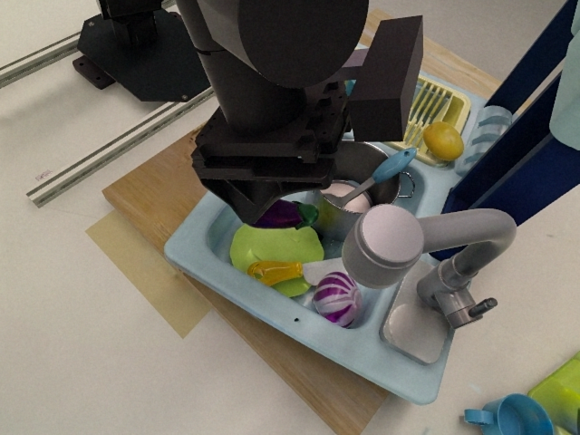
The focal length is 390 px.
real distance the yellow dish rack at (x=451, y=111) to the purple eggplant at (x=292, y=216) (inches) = 12
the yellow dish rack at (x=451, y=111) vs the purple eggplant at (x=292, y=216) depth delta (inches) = 6
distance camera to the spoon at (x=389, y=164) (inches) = 16
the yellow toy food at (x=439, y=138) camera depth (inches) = 17
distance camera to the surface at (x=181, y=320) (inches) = 17
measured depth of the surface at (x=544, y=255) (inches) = 21
